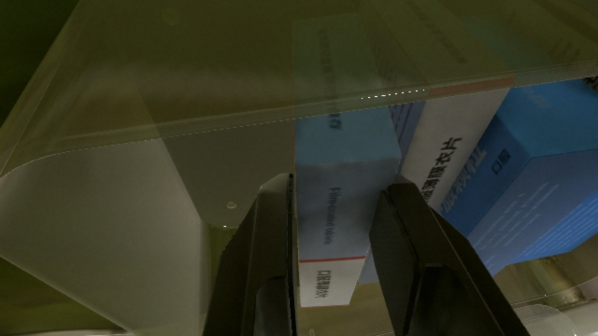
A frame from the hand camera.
The distance from the camera to pixel 403,317 is 2.6 inches.
The image puts pixel 309,252 at a depth of 4.1 inches.
Going straight from pixel 14,299 to pixel 309,252 covers 10.9 inches.
The image puts pixel 63,317 at a depth of 11.4 inches.
